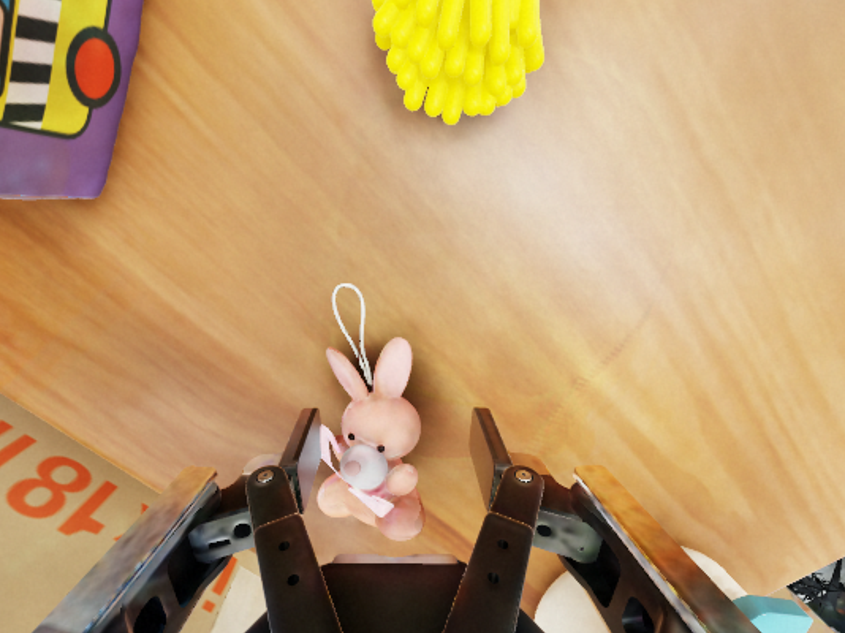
How far across, left or right, is pixel 185,165 from the jaws (m)? Digits only. Positive means left. +0.075
Q: Based on the wrist camera image, which vertical direction must the end effector shift to point directly at pixel 185,165? up
Fingertips to pixel 791,68, what's the distance (m)? Digits only. 0.189
